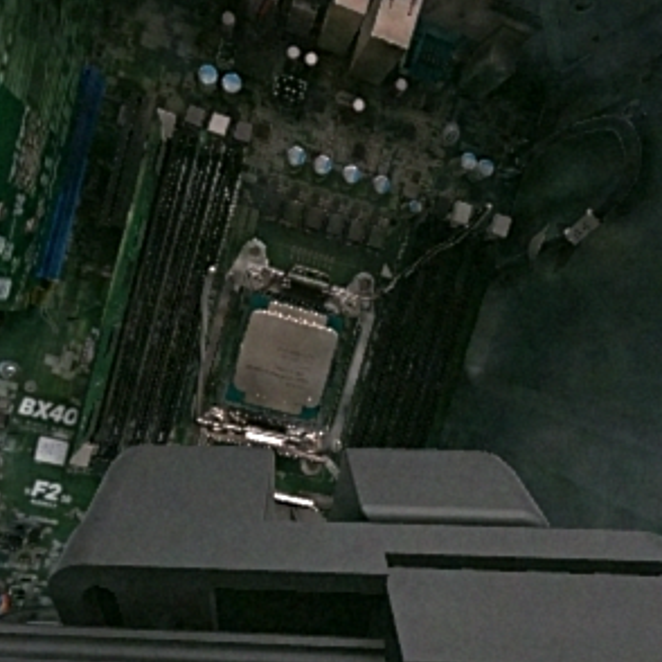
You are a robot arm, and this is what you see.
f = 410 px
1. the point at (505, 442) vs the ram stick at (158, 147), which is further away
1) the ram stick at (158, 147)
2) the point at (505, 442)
2
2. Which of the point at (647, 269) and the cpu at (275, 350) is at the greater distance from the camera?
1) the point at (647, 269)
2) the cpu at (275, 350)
2
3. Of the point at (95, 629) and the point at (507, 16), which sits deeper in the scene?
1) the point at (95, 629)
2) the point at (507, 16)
2
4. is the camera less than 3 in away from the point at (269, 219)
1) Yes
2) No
2
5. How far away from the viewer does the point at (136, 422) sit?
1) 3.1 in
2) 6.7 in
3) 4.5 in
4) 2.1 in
2
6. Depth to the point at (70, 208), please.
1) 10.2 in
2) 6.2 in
2
